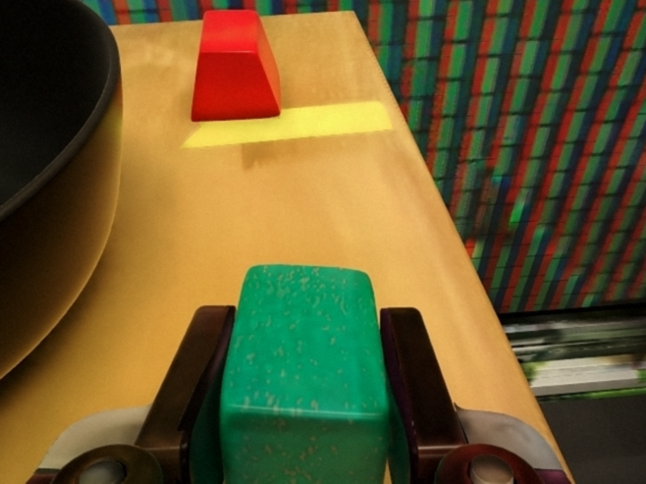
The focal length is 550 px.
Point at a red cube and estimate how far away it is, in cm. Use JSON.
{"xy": [245, 50], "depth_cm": 22.1}
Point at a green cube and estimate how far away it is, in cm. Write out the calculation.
Location: (298, 388)
Endpoints: (223, 374), (385, 374)
Size in the image = 385 − 223 = 162 px
Actual size ≈ 2.4 cm
Depth = focal length × actual size / size in the image = 550 × 2.4 / 162 = 8.1 cm
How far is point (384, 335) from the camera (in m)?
0.092
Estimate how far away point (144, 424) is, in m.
0.071
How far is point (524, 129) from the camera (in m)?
0.649
